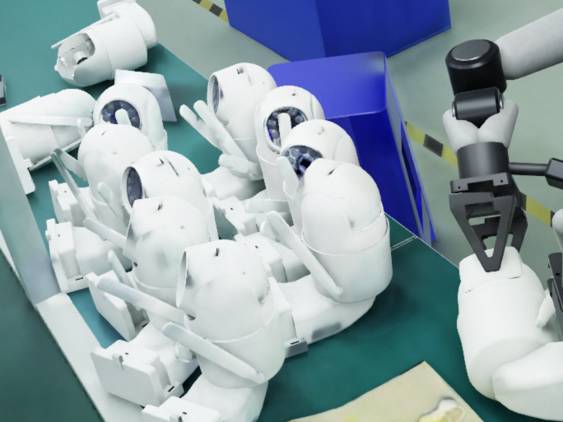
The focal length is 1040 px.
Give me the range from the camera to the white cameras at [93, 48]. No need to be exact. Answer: About 6 feet.
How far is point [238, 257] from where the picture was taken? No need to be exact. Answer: Estimated at 3 feet.
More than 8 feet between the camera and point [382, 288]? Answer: No.
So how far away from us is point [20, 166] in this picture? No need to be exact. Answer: The depth is 5 feet.
